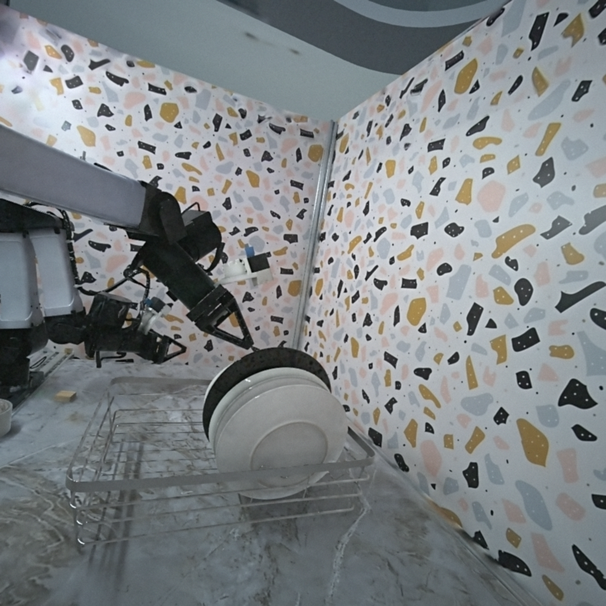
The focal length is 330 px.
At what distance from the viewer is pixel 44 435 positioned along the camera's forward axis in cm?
59.2

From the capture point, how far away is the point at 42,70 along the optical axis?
0.915m

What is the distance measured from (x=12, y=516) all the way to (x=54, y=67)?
1.109 meters

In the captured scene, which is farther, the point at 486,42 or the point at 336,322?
the point at 336,322

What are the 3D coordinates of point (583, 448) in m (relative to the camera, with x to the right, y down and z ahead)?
(0.358, 0.186, 0.420)

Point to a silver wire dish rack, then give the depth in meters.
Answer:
(123, 485), 0.357 meters

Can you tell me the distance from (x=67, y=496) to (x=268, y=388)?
0.319 meters

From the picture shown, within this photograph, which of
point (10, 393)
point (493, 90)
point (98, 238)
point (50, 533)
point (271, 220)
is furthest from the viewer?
point (271, 220)

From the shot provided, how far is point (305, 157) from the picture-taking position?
1.202 m

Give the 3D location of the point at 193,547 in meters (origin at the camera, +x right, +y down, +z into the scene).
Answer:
(-0.139, 0.310, 0.418)

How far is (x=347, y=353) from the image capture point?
0.969 metres

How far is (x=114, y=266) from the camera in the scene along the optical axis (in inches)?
41.09

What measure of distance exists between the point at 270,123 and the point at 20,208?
31.53 inches

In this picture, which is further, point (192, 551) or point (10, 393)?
point (10, 393)

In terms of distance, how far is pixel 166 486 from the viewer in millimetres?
375

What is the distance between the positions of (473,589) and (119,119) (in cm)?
134.0

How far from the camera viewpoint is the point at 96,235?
3.333ft

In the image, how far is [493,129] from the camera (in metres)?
0.616
